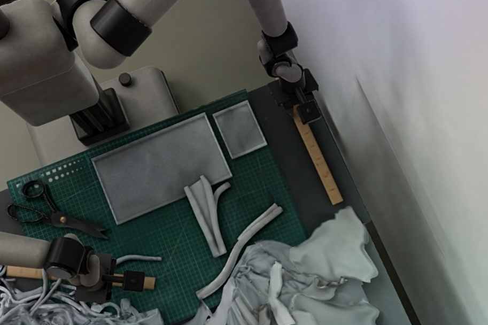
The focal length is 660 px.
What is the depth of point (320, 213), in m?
1.532
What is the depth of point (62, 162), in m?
1.538
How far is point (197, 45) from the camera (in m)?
2.402
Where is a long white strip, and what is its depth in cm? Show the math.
Position in the image: (245, 234)
Endpoints: (198, 299), (276, 204)
Apparent span = sqrt((276 - 198)^2 + (299 - 204)^2) = 123 px
True span ≈ 27.5 cm
Depth = focal length * true span / apparent span = 660 * 27.5 / 123 = 147.6 cm
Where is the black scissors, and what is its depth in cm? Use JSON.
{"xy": [93, 230], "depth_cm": 149.5}
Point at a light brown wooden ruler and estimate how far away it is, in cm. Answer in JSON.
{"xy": [320, 163], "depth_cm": 153.0}
